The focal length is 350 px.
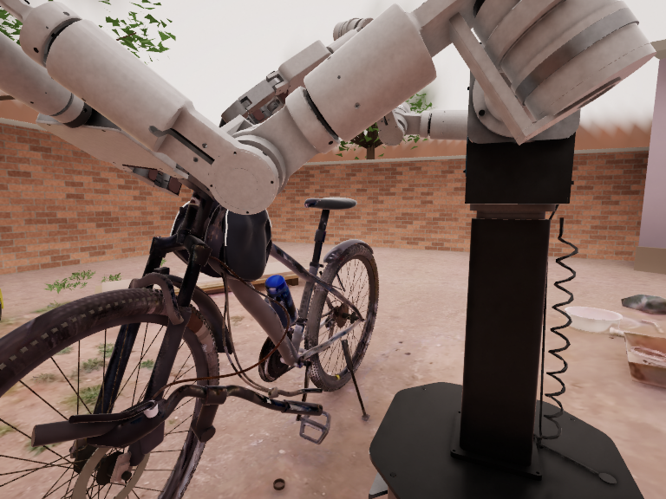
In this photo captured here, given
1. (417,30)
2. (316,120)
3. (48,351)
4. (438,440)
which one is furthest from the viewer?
(438,440)

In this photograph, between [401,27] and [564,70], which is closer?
[564,70]

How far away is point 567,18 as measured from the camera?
312 millimetres

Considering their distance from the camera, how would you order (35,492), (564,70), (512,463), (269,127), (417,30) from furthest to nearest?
1. (35,492)
2. (512,463)
3. (269,127)
4. (417,30)
5. (564,70)

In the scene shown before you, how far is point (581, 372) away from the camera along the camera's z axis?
1.738 metres

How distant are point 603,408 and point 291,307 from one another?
52.71 inches

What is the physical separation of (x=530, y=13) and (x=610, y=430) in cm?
154.3

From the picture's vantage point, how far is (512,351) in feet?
2.359

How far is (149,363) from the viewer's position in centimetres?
180.0

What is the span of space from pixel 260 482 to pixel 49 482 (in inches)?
24.22

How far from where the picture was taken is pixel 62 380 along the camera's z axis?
5.263 ft

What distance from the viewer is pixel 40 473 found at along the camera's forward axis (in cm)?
107.2

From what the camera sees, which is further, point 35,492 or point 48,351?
point 35,492

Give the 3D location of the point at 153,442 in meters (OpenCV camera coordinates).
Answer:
(-0.341, 0.366, 0.671)

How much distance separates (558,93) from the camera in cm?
33.1

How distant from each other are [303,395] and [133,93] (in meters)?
1.025

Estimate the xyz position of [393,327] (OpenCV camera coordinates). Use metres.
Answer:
(0.410, 0.528, 2.412)

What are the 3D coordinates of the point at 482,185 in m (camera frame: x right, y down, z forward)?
(0.272, -0.116, 0.645)

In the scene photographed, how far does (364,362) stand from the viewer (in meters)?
1.856

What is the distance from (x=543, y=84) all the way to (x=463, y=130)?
0.825 m

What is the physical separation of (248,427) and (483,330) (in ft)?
3.198

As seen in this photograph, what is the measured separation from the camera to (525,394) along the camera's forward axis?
2.358 feet

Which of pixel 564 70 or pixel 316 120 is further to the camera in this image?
pixel 316 120
